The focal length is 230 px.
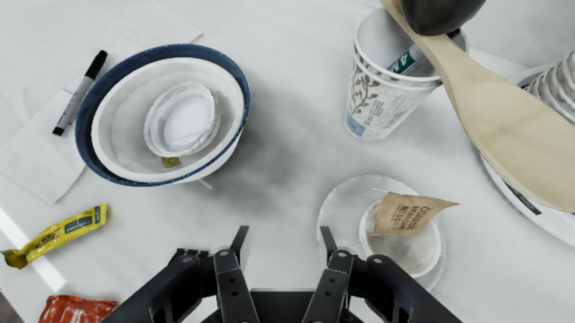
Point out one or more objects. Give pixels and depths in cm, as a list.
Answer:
- plastic lid (179, 110): 28.8 cm
- plastic cover (210, 136): 26.1 cm
- wooden spoon (523, 148): 14.0 cm
- brown paper packet (418, 207): 17.4 cm

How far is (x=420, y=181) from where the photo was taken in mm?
267

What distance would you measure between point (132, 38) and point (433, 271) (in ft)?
1.689

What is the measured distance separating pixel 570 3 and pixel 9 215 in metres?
0.679

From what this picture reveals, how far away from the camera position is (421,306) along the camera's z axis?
0.095 m

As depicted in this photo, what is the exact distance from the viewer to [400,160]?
27.8 cm

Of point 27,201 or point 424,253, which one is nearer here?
point 424,253

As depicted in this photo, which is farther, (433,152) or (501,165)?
(433,152)

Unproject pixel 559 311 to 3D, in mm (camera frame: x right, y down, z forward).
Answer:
(248, 138, 213)

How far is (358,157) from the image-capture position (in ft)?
0.923

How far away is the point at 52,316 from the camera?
0.707 feet

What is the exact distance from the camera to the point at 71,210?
0.871 feet

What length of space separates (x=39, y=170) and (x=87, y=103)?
0.396 ft

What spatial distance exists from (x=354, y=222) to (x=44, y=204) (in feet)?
1.155

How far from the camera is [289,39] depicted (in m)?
0.367

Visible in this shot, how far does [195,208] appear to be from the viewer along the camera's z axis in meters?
0.262

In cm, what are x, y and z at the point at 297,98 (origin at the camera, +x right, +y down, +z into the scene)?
(1.4, -8.7, 32.0)

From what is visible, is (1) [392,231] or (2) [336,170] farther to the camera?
(2) [336,170]
